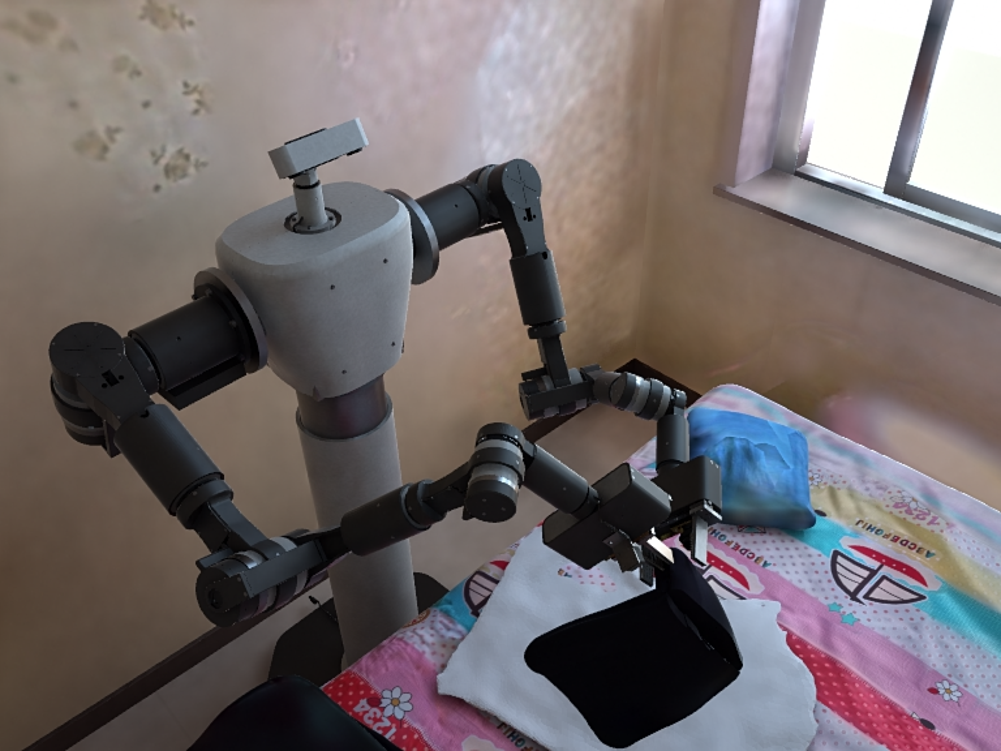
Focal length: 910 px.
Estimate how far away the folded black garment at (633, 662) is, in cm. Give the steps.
True span ~ 25.2 cm
Edge pixels: (572, 704), (720, 604)
Span in pixels = sqrt((720 - 572)**2 + (704 - 604)**2) = 179 px
Depth = focal length * true span / span in pixels = 910 * 25.2 / 179 = 128.1 cm
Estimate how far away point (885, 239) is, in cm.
223.2
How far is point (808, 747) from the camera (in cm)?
147.4
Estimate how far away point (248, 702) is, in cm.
139.5
